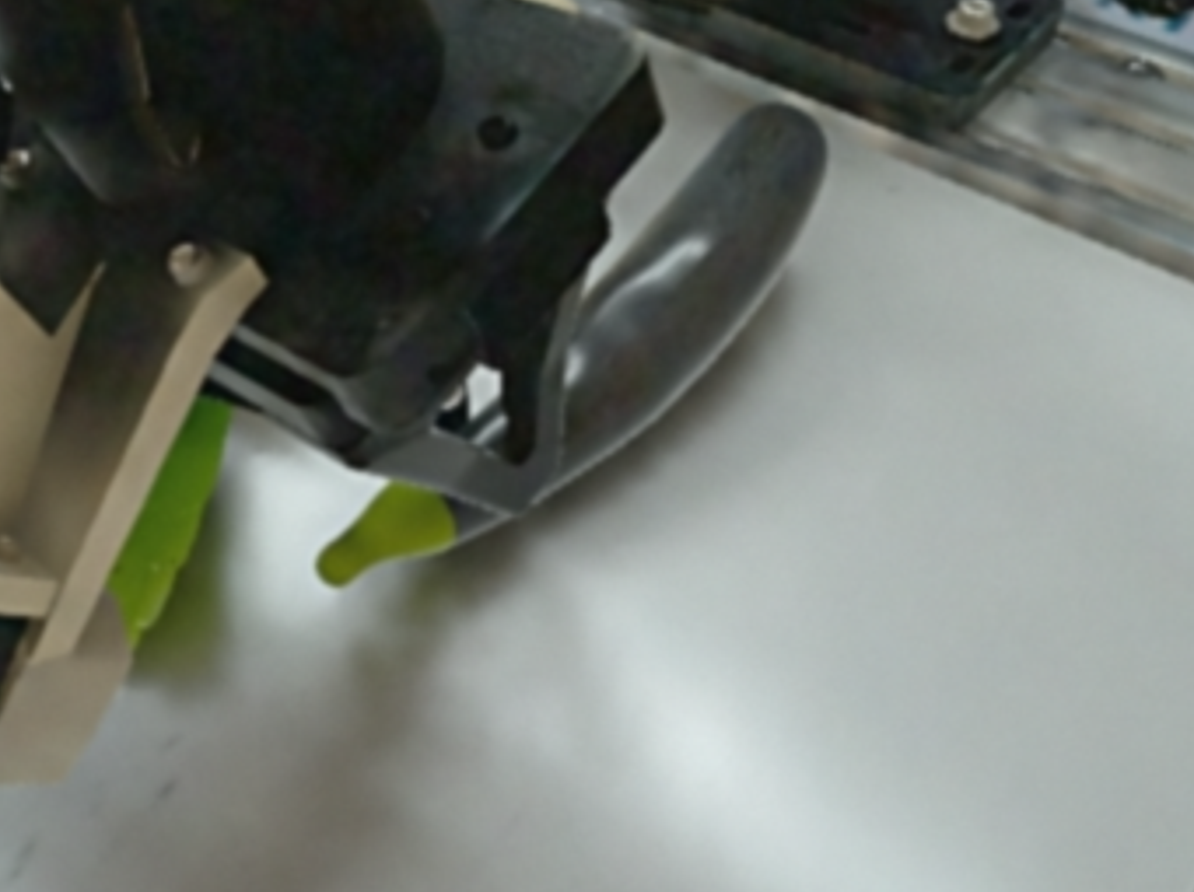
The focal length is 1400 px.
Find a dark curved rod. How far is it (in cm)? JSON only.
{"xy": [705, 246], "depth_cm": 30.1}
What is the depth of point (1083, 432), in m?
0.319
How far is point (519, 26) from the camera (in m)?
0.201
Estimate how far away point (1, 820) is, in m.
0.257
